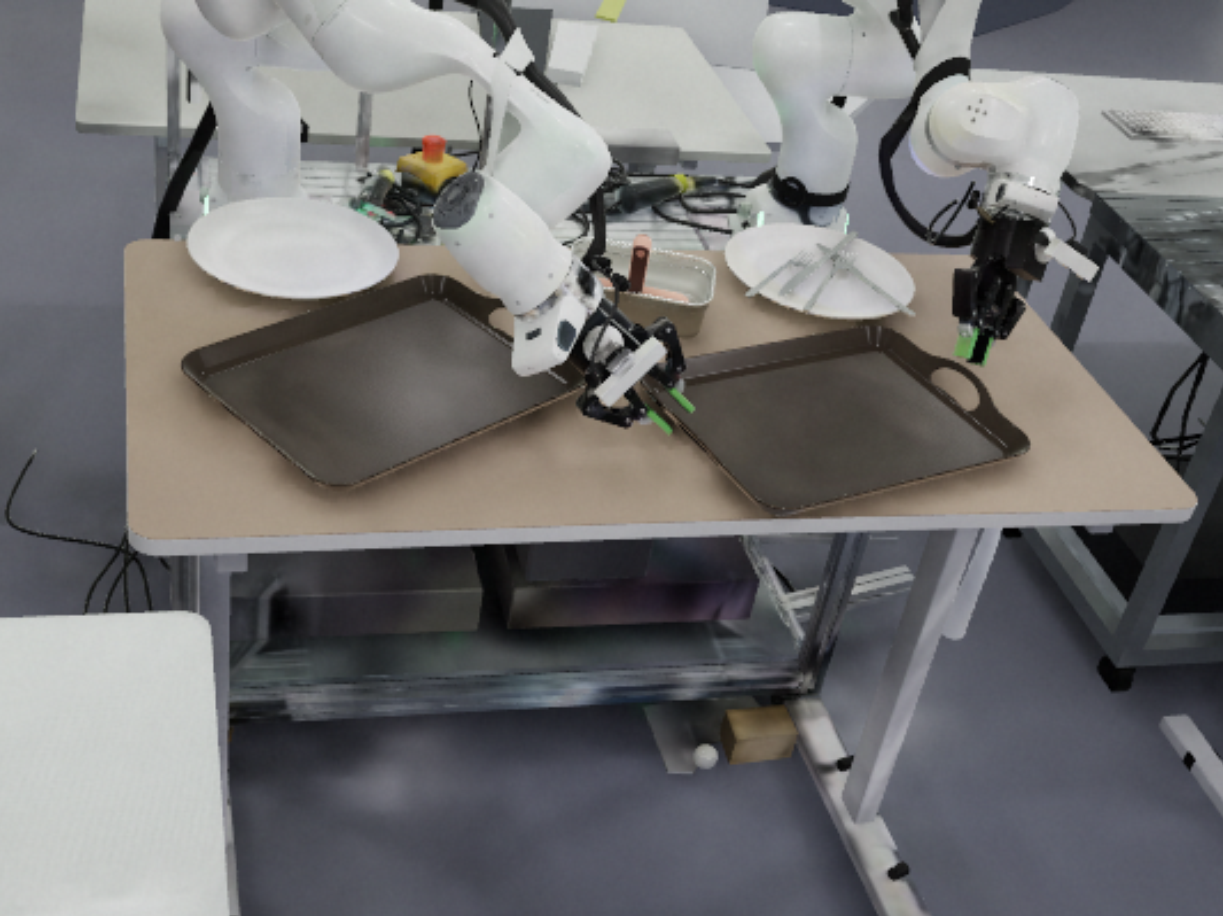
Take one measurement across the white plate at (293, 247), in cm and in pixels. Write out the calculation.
Real size ~ 25.6 cm
Endpoints: (188, 247), (396, 247)
Size in pixels = 396 - 188 = 208 px
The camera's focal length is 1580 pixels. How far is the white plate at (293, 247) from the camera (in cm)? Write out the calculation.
Depth = focal length * real size / size in pixels = 1580 * 25.6 / 208 = 194.5 cm
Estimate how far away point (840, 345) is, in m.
1.983
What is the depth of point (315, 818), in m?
2.404
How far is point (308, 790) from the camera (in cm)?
244.7
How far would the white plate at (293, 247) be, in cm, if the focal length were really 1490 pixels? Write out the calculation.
Depth = focal length * real size / size in pixels = 1490 * 25.6 / 208 = 183.4 cm
